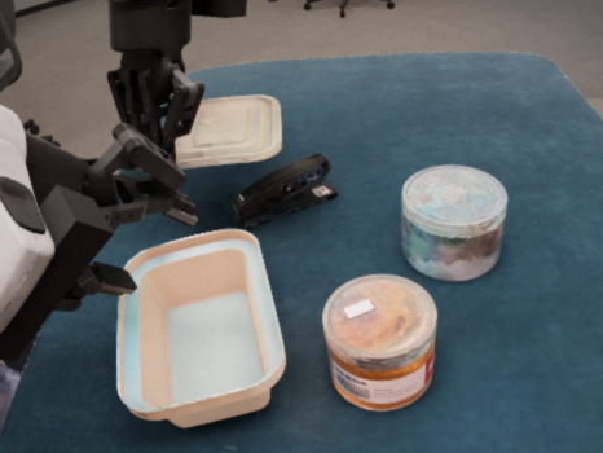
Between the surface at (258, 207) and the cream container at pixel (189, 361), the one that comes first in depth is the cream container at pixel (189, 361).
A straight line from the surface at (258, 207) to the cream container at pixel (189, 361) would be 19.5 centimeters long.
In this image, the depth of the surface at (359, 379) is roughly 38.6 centimeters.
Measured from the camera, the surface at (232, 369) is 45.8 centimeters away.
